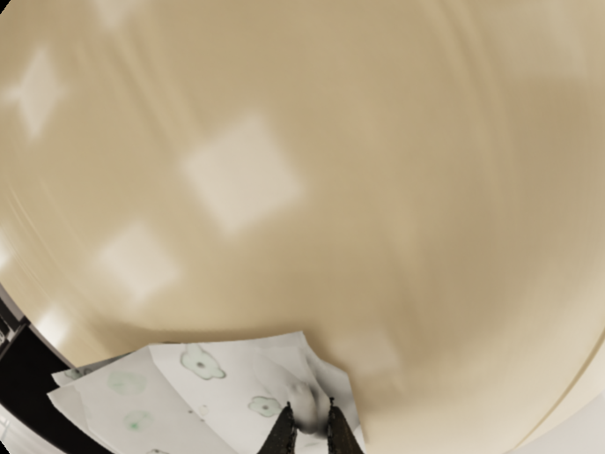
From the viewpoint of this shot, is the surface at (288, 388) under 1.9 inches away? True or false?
false
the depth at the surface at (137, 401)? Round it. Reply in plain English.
The surface at (137, 401) sits about 3 inches away.
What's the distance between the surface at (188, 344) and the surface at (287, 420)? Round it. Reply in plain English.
Roughly 2 inches in a straight line.
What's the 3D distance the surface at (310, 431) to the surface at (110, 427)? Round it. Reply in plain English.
4 inches or so.
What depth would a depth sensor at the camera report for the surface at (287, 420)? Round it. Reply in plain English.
Depth: 3 inches.
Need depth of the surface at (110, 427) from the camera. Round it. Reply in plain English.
Maybe 3 inches.
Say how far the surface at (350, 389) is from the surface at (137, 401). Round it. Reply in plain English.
Roughly 4 inches in a straight line.
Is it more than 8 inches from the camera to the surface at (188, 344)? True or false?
false
